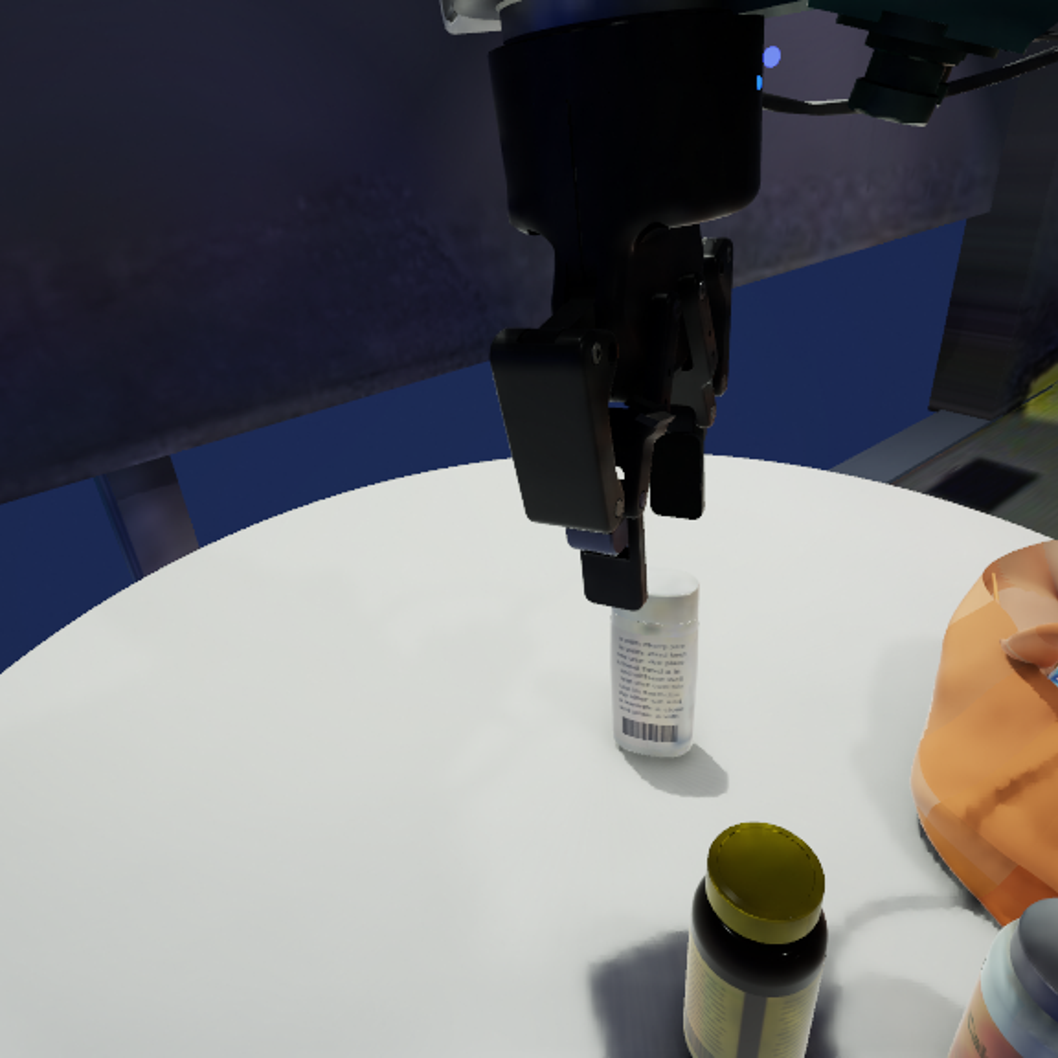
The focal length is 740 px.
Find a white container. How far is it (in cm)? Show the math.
Pixel: (658, 704)
Edge pixels: (610, 683), (696, 686)
Span in pixels = √((696 - 610)² + (686 - 683)²) = 86 px
Actual span ≈ 4.9 cm
Depth = focal length × actual span / span in pixels = 740 × 4.9 / 86 = 42.2 cm
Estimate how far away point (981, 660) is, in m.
0.384
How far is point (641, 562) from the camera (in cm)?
24.5
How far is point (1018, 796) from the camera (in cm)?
33.1
